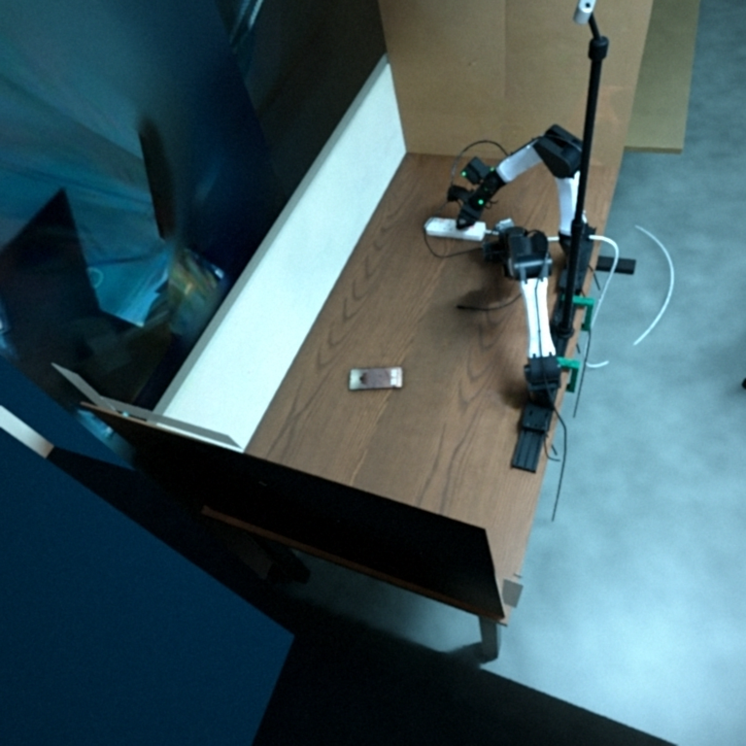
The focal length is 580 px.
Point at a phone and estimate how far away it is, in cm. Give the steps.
Pixel: (357, 379)
Endpoints: (349, 380), (402, 377)
Size in the image = √((402 − 349)² + (380 − 377)²) = 53 px
Real size ≈ 16.1 cm
Distance from the camera = focal length × real size ÷ size in the image = 580 × 16.1 ÷ 53 = 176.2 cm
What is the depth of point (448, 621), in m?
2.001
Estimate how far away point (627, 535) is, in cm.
205.7
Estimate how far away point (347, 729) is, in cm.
186.8
